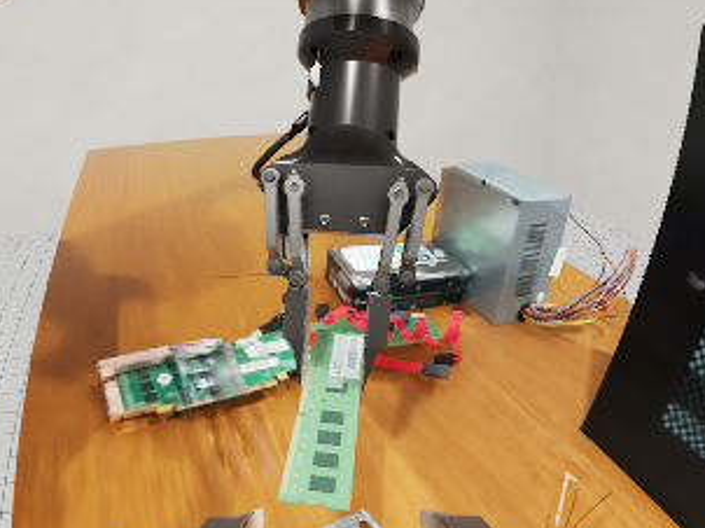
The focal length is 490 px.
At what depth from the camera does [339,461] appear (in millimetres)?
206

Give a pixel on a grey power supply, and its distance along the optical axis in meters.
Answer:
(475, 209), 0.551 meters

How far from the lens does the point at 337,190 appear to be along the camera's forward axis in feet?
0.804

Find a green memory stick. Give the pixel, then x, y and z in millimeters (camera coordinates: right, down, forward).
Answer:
(316, 442), at (-16, 83, 215)

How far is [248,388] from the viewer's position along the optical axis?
1.254ft

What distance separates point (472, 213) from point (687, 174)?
11.62 inches

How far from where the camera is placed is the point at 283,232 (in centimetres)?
27.0

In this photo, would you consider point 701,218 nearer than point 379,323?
No

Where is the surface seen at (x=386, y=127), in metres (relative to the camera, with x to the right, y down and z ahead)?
(0.017, -0.069, 0.240)

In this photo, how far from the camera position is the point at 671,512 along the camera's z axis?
0.940ft

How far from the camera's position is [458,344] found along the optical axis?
0.493m

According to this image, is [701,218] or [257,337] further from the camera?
[257,337]

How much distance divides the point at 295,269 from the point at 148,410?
206 millimetres

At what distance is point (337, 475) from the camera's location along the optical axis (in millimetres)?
198

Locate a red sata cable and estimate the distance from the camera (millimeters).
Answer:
(449, 335), 467 millimeters

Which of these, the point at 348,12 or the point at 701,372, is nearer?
the point at 348,12

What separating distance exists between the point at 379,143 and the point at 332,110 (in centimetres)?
2.8

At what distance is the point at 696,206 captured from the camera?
26.9cm

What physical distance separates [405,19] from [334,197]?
0.344 feet

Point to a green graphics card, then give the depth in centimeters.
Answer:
[185, 370], 38.8 centimeters

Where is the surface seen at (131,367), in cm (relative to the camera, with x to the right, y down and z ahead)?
(-18.5, 8.6, 37.4)
